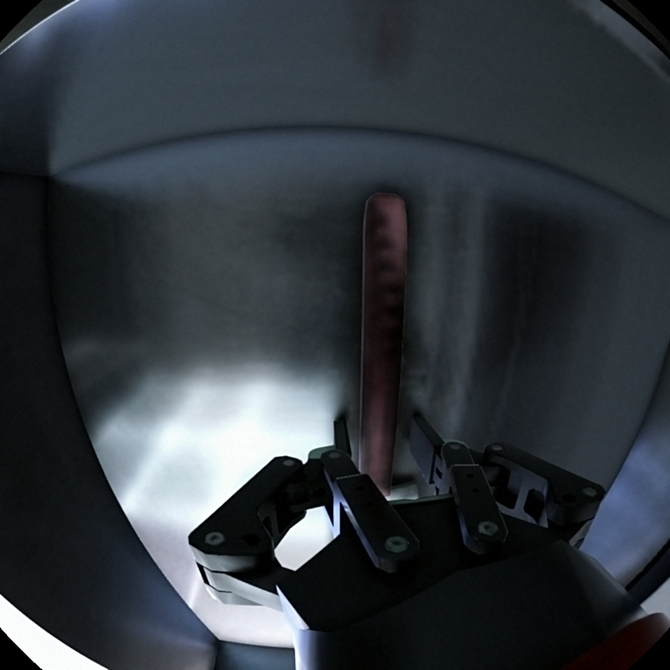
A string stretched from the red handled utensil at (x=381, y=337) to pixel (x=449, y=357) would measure 44 millimeters.
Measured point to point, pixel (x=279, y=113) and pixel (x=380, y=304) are 94 millimeters apart.
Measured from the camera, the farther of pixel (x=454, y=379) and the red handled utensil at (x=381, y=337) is pixel (x=454, y=379).
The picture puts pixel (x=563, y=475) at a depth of 84 millimeters.
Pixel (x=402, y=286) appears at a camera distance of 132 millimeters.
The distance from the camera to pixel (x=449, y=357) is 154 millimeters.
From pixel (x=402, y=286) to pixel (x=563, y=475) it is 104 millimeters.
